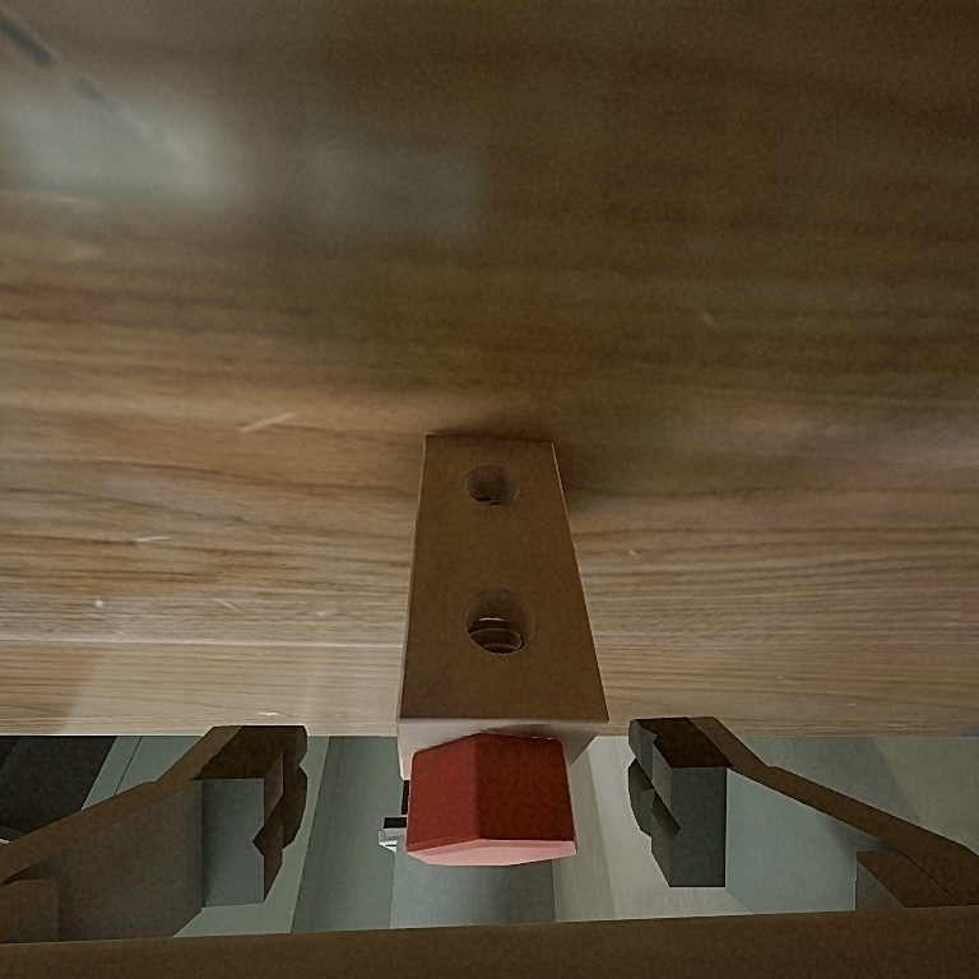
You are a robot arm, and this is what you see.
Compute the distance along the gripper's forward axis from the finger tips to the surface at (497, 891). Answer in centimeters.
30.2 cm
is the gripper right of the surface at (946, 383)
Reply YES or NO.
NO
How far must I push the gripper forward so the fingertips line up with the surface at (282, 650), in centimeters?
9.7 cm
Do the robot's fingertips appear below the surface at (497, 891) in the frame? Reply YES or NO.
NO
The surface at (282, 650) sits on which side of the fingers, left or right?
left
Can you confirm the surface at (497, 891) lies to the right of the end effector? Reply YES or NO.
YES
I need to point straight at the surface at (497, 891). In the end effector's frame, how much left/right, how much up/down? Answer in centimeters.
2.5 cm to the right; 30.0 cm down
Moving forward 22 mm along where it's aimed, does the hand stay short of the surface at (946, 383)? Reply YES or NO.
NO
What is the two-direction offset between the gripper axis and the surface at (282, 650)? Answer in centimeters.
7.2 cm to the left; 1.5 cm down
